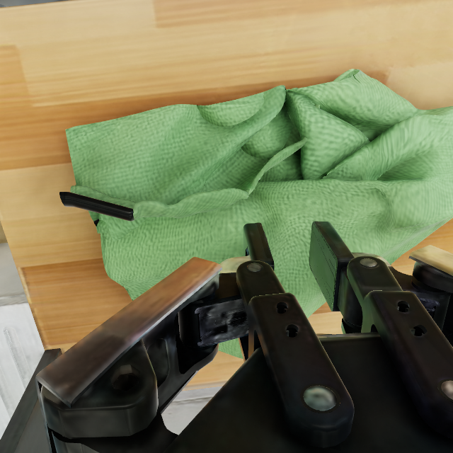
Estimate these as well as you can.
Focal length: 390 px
Depth-wise, along the approach, the point at (267, 124) lies in front of the fingers by 0.050 m.
The point at (110, 92) is located 0.120 m from the end effector's fingertips.
The side of the gripper that the point at (78, 281) is on is the left.
Looking down the gripper's axis, the fingertips are behind the point at (78, 281) by 0.063 m.
